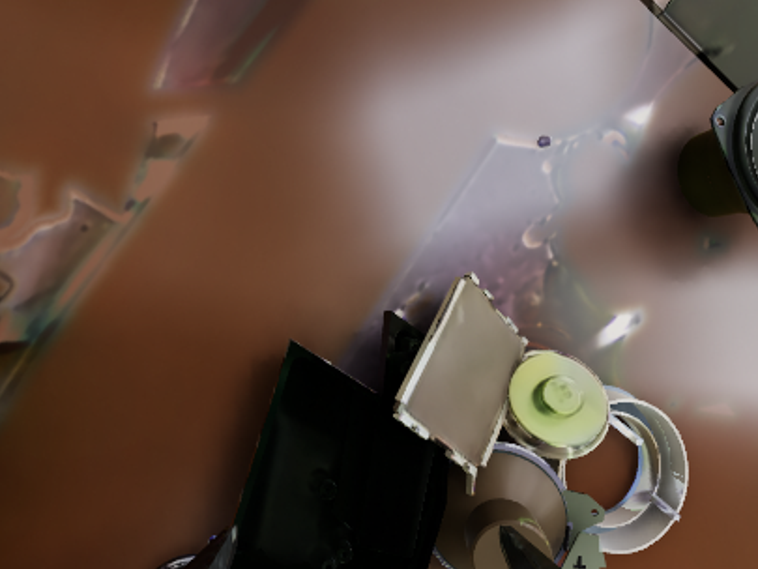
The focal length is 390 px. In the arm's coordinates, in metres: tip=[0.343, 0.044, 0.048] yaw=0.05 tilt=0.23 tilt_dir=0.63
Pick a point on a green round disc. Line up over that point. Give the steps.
Green round disc: at (553, 392)
Going straight down, the gripper lands at: (343, 459)
Error right in the picture ≈ 0.100 m
Error up in the picture ≈ 0.026 m
Picture right, in the arm's axes = (cos(yaw), sin(yaw)) = (cos(0.05), sin(0.05)) = (0.999, 0.050)
Picture up, in the arm's axes = (-sin(yaw), cos(yaw)) = (-0.050, 0.999)
Move = error right * picture right + error up * picture up = 0.100 * (0.999, 0.050) + 0.026 * (-0.050, 0.999) = (0.099, 0.031) m
New position = tip + move = (0.343, 0.044) + (0.099, 0.031) = (0.442, 0.075) m
Length of the move = sqrt(0.099^2 + 0.031^2) = 0.104 m
Lined up before the move (within 0.02 m)? 0.104 >= 0.02, so no
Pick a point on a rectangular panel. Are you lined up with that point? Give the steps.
Rectangular panel: at (468, 390)
Going straight down, the gripper lands at: (343, 459)
Error right in the picture ≈ 0.057 m
Error up in the picture ≈ 0.028 m
Picture right, in the arm's axes = (cos(yaw), sin(yaw)) = (cos(0.05), sin(0.05)) = (0.999, 0.050)
Picture up, in the arm's axes = (-sin(yaw), cos(yaw)) = (-0.050, 0.999)
Move = error right * picture right + error up * picture up = 0.057 * (0.999, 0.050) + 0.028 * (-0.050, 0.999) = (0.056, 0.031) m
New position = tip + move = (0.343, 0.044) + (0.056, 0.031) = (0.399, 0.075) m
Length of the move = sqrt(0.056^2 + 0.031^2) = 0.064 m
Lined up (within 0.02 m)? 0.064 >= 0.02, so no
